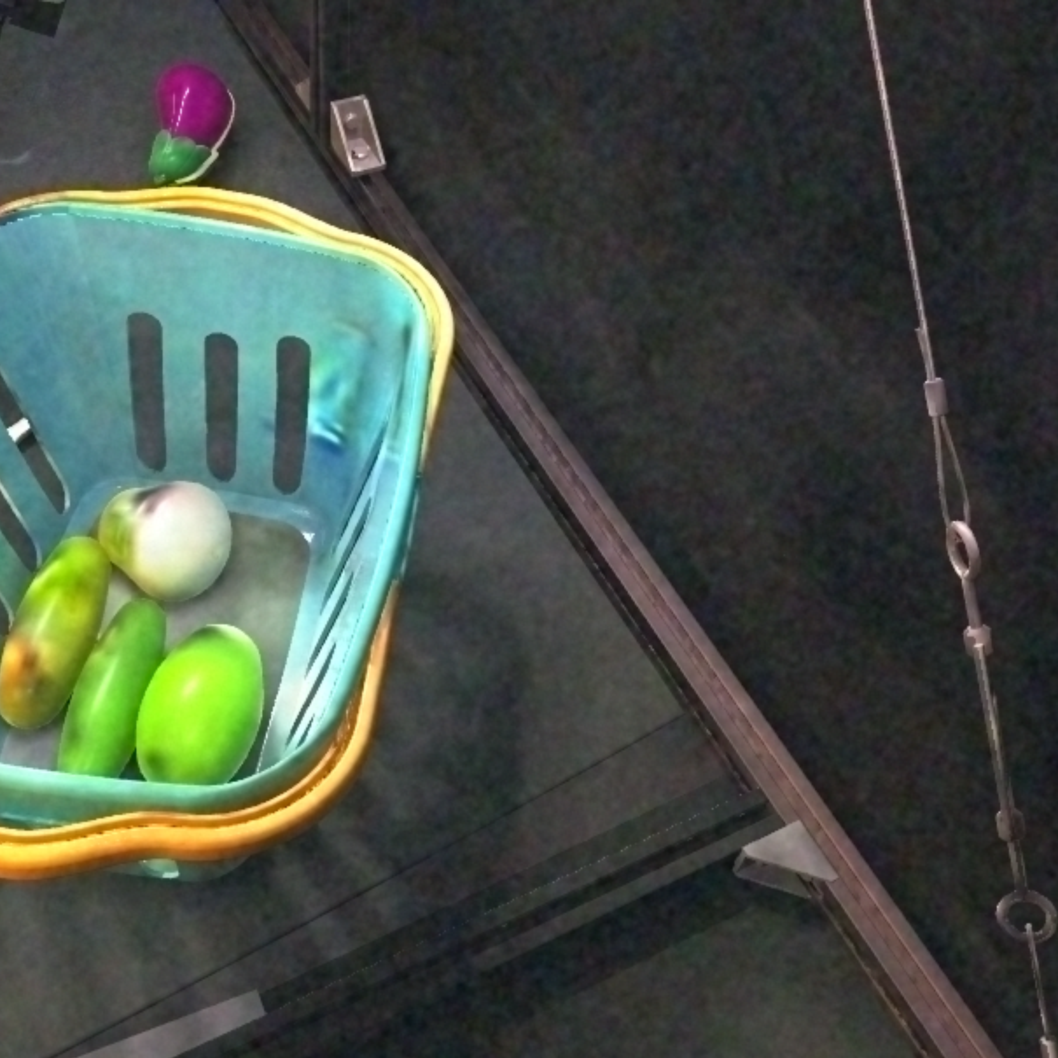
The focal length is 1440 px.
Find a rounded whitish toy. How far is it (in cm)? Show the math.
Location: (187, 523)
Edges: (123, 491), (218, 576)
Size in the image = √((218 - 123)² + (576 - 491)²) = 127 px
Actual size ≈ 5.1 cm
Depth = focal length · actual size / size in the image = 1440 · 5.1 / 127 = 57.8 cm
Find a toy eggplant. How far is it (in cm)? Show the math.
Location: (180, 146)
Edges: (161, 124), (228, 130)
Size in the image = √((228 - 161)² + (130 - 124)²) = 67 px
Actual size ≈ 3.5 cm
Depth = focal length · actual size / size in the image = 1440 · 3.5 / 67 = 75.2 cm
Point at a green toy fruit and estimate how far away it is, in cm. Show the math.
Location: (186, 744)
Edges: (142, 704), (261, 704)
Size in the image = 261 - 142 = 119 px
Actual size ≈ 4.3 cm
Depth = focal length · actual size / size in the image = 1440 · 4.3 / 119 = 52.0 cm
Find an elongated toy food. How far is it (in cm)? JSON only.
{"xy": [46, 640], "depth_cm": 54.5}
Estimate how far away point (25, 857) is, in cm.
39.6
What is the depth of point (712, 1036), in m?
0.52
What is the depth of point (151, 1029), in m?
0.50
